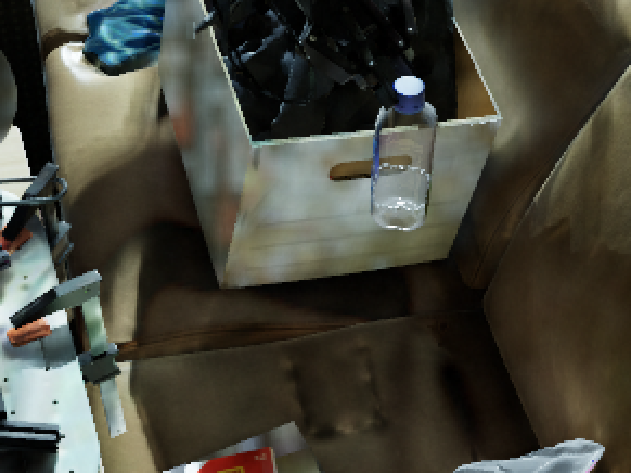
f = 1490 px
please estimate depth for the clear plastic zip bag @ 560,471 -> About 1.54 m.
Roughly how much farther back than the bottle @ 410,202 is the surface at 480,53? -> About 0.36 m.
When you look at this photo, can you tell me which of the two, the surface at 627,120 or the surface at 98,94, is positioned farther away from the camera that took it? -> The surface at 98,94.
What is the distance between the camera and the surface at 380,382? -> About 1.79 m.
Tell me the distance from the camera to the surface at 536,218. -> About 1.71 m.
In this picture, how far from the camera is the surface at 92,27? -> About 2.18 m.
